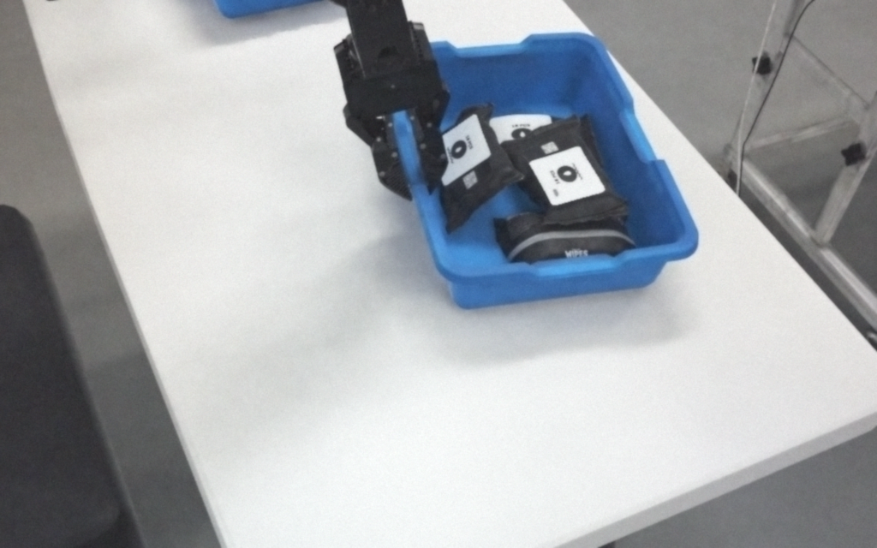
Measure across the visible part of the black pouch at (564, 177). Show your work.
Actual size ≈ 7.6 cm
Endpoints: (527, 198), (596, 161)
Size in pixels = sqrt((596 - 527)^2 + (198 - 161)^2) = 78 px
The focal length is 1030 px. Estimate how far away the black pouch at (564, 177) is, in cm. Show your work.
Distance = focal length * actual size / size in pixels = 1030 * 7.6 / 78 = 100.4 cm
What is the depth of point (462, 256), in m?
0.98
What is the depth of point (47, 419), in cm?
122.6
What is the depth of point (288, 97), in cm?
111.6
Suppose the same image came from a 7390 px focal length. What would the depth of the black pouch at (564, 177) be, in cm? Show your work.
Distance = focal length * actual size / size in pixels = 7390 * 7.6 / 78 = 720.1 cm
